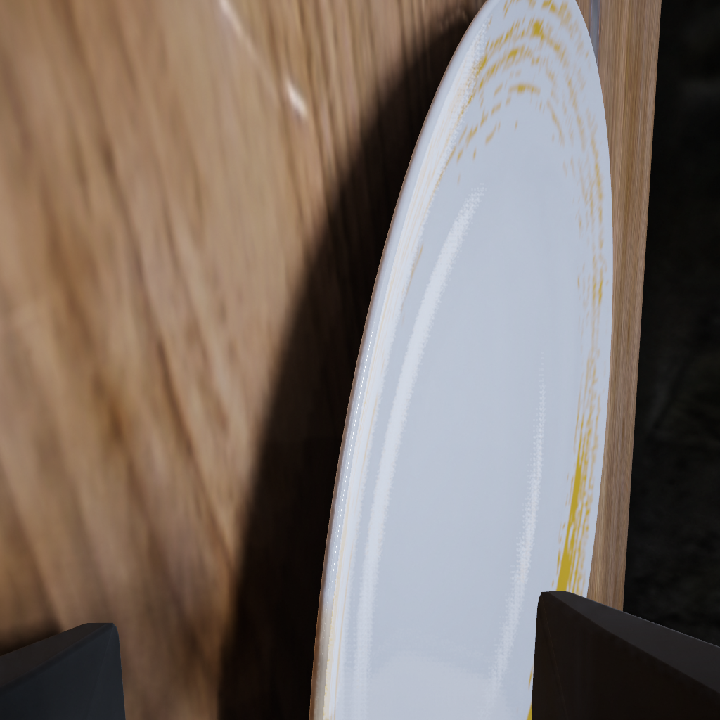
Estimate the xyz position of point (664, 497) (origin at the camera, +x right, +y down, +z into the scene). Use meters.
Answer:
(0.283, 0.128, 0.718)

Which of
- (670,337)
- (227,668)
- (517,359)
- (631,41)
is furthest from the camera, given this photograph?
(670,337)

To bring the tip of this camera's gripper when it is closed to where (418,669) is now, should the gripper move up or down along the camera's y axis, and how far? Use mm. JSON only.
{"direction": "down", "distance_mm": 40}

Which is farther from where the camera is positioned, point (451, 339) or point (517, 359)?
point (517, 359)

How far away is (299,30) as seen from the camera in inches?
4.15

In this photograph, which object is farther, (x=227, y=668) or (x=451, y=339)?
(x=451, y=339)

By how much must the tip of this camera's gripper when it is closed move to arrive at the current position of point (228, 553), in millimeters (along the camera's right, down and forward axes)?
(-14, -3, 31)

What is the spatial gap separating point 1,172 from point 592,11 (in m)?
0.288

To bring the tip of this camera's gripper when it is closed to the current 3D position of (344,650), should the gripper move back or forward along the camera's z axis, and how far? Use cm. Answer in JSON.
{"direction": "forward", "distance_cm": 4.9}

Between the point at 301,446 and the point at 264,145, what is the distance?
0.147ft

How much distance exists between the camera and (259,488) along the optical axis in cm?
10.8

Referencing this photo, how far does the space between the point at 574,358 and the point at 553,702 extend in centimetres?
24.1

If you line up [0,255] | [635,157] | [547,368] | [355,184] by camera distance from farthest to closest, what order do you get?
[635,157] → [547,368] → [355,184] → [0,255]

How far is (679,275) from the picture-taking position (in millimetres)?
608

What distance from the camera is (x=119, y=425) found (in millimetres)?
81

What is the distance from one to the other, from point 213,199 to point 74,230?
0.022m

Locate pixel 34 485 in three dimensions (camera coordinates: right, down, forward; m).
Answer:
(-0.030, 0.012, 0.071)

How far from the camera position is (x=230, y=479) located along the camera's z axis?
101mm

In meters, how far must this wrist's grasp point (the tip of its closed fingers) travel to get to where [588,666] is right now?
0.027

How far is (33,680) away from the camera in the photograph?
0.171ft

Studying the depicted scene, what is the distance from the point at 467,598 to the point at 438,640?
0.023 metres

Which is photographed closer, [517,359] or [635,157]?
[517,359]

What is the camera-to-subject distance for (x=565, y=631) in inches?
2.37

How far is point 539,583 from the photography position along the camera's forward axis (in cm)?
29.0

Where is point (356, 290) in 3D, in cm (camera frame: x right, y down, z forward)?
(-0.1, -1.2, 13.0)

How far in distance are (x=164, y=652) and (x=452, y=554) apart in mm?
107

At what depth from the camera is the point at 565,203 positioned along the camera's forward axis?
24.6 cm
